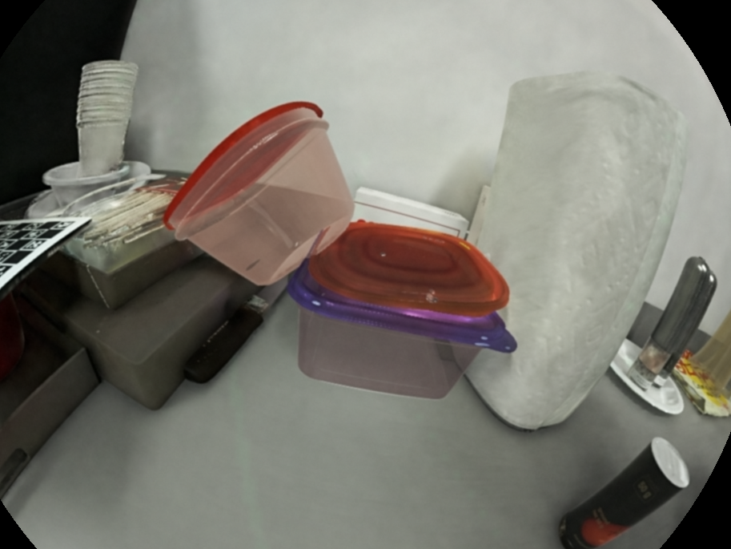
Tell me how far into the scene the small black spice jar at (566, 515) sits, measured from the camera. Answer in centimetres.
=> 11.1 centimetres
Less than 30 centimetres from the camera: is that where the spot at (287, 473) is?
=> yep
Check whether the distance from the camera to the red lid at (471, 280) is below 40 centimetres.
=> yep
Find the depth of the spot at (170, 77). Answer in centimetres.
=> 31.1 centimetres
The spot at (267, 393) is how far from the camera (centimetres)?
=> 18.3 centimetres
depth from camera for the spot at (331, 484)
Answer in centimetres.
=> 13.3 centimetres
